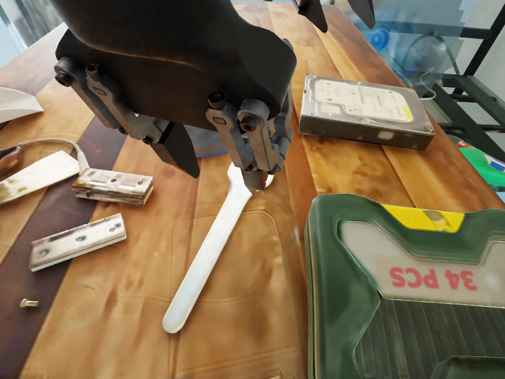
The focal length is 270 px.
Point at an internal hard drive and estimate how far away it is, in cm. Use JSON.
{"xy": [340, 105], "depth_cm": 32.8}
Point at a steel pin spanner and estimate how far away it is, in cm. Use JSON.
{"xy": [187, 286], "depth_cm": 19.2}
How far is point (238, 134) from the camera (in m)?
0.111
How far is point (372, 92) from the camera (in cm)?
35.4
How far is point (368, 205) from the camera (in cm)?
20.5
